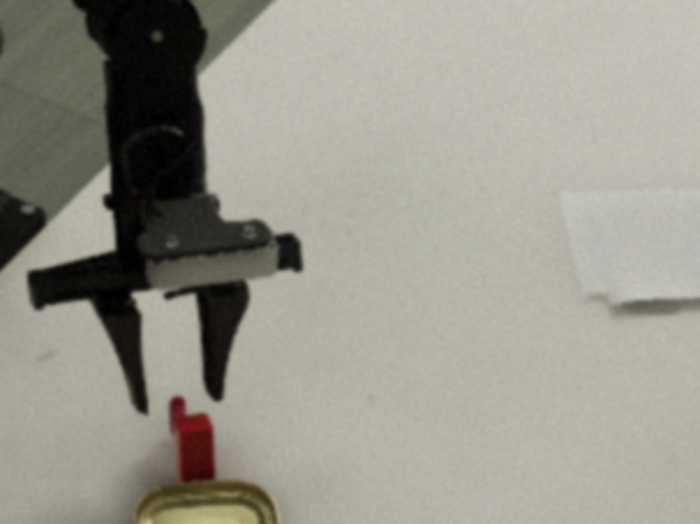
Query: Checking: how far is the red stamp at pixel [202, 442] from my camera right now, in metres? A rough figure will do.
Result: 1.9 m.
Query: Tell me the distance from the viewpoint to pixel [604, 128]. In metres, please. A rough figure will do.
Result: Approximately 2.2 m.
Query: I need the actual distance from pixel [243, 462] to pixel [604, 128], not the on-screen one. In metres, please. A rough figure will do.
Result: Just about 0.4 m.
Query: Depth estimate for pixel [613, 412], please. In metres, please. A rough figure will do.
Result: It's roughly 2.0 m from the lens.
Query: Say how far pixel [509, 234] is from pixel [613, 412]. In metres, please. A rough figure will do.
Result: Around 0.2 m.
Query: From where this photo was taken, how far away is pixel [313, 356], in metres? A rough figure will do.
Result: Its depth is about 2.0 m.
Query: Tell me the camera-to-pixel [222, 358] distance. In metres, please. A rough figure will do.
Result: I'd say 1.9 m.
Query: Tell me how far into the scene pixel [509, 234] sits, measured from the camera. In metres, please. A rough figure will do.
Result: That's 2.1 m.
